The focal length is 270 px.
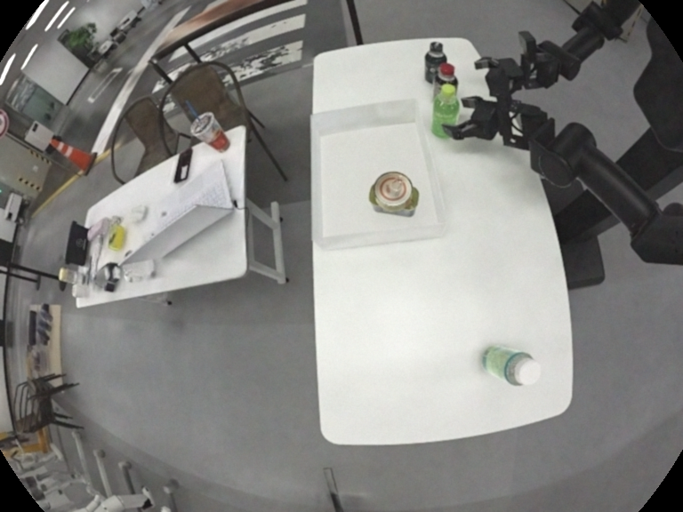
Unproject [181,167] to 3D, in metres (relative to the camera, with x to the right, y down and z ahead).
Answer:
(-0.645, -0.358, 0.922)

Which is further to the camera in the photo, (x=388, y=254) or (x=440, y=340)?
(x=388, y=254)

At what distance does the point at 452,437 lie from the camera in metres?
0.444

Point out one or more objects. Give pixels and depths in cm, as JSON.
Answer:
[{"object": "chair", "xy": [196, 84], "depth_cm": 119.6}, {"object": "laptop", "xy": [195, 210], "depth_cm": 60.7}, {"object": "white bin", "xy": [383, 141], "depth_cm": 64.0}, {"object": "black case", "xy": [76, 232], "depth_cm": 94.5}]

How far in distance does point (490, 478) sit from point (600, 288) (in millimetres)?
1226

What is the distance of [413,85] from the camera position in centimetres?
67.3

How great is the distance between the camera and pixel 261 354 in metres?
1.381

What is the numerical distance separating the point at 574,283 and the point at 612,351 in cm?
65.4

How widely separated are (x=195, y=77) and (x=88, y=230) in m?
1.059

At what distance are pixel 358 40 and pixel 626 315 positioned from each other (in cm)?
221.4

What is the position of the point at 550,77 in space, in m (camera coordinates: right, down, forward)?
(0.546, -0.465, 0.444)

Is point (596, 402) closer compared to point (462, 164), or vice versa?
point (462, 164)

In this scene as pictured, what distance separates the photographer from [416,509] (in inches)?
38.39

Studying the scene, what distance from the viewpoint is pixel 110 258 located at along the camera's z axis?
94.2 cm

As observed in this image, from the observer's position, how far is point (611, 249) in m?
1.063

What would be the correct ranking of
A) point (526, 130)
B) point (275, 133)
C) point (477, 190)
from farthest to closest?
1. point (275, 133)
2. point (477, 190)
3. point (526, 130)

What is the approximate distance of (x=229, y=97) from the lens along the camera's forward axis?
1338 mm

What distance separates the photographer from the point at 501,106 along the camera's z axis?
0.399 meters
